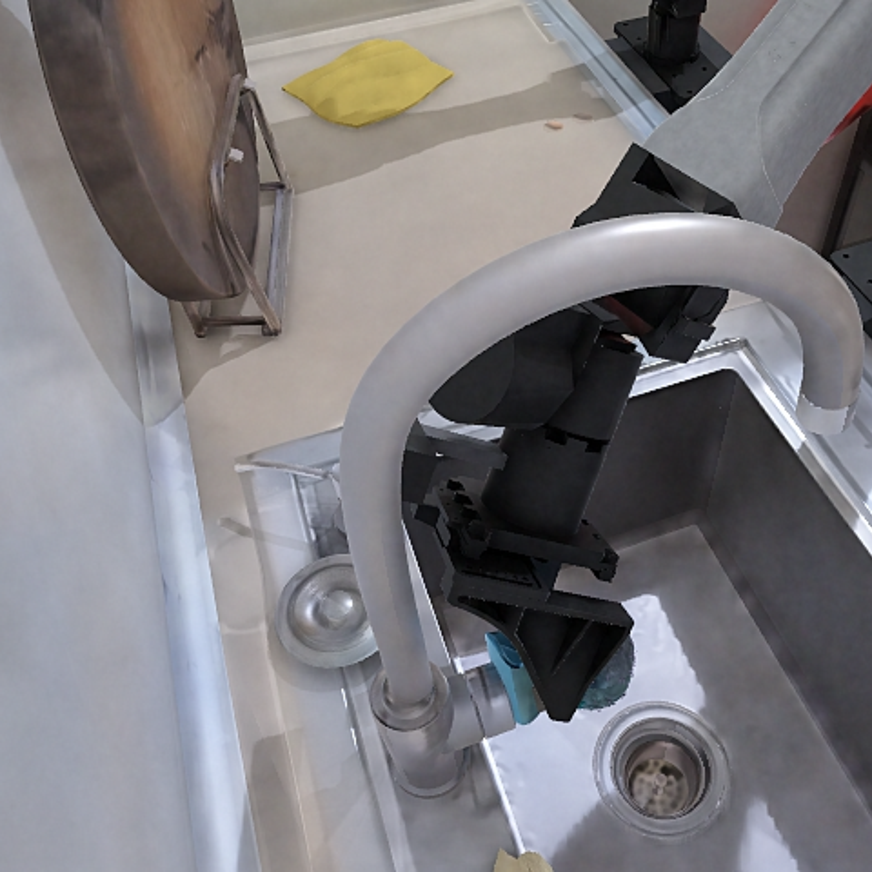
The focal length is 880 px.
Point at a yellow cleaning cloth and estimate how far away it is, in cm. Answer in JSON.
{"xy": [366, 91], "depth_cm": 101.4}
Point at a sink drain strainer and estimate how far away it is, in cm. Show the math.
Position in the image: (662, 767)
Edges: (632, 751), (688, 807)
Apparent size = √((688 - 632)² + (807 - 751)²) = 79 px
True size ≈ 7.0 cm
Distance from the camera = focal length · true size / apparent size = 880 · 7.0 / 79 = 78.0 cm
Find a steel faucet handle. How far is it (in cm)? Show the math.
Position in the image: (493, 696)
Edges: (479, 664), (502, 733)
Apparent size = √((502 - 479)² + (733 - 664)²) = 73 px
True size ≈ 4.0 cm
Distance from the camera = focal length · true size / apparent size = 880 · 4.0 / 73 = 48.2 cm
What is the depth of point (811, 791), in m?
0.735
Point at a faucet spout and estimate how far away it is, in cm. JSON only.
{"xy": [371, 531], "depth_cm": 33.1}
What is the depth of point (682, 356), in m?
0.441
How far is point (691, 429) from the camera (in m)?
0.799
